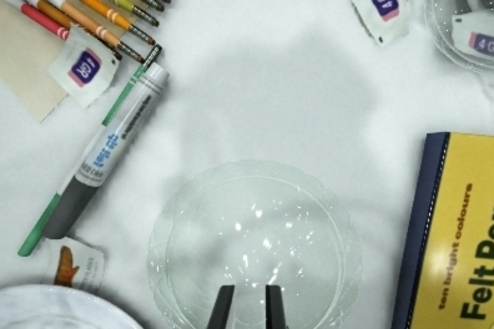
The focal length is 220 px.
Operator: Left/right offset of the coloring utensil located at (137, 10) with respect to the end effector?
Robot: left 7.6 cm
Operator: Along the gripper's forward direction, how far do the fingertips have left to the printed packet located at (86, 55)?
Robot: 6.7 cm
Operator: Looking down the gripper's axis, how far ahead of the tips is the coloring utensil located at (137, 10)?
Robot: 6.7 cm
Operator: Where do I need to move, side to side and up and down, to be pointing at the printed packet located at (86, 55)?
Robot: left 11.1 cm; up 12.9 cm
